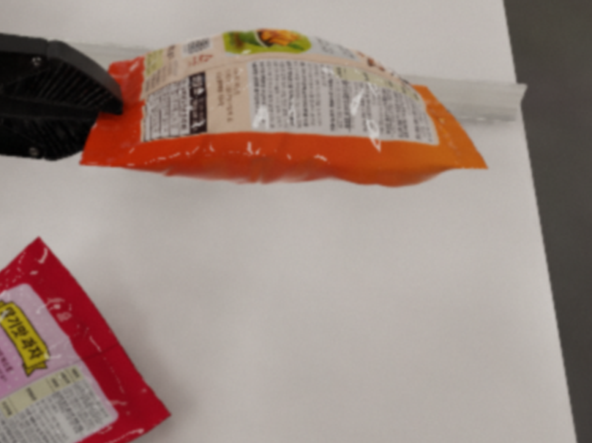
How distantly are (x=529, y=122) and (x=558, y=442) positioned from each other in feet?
4.463

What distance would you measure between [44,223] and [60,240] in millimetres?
24

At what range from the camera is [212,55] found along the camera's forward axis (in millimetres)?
414

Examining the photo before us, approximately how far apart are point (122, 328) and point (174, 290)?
5.1 cm

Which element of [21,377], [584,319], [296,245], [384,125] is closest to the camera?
[384,125]

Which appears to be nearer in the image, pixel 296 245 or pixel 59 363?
pixel 59 363

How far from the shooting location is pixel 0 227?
0.628 m

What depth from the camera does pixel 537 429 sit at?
1.741ft

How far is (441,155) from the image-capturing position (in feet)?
1.252

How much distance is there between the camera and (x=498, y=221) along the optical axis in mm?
645

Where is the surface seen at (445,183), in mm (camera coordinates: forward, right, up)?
(670, 147, 37)

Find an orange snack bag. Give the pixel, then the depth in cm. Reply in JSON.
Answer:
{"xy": [254, 112], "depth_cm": 37.7}

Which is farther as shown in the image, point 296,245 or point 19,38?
point 296,245

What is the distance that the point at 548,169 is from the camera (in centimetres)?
166.1

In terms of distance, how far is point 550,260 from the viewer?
1.509m

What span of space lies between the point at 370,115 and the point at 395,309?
24.4 centimetres

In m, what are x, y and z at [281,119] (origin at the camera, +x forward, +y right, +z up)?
(0.380, -0.007, 0.056)

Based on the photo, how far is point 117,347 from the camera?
1.755 ft
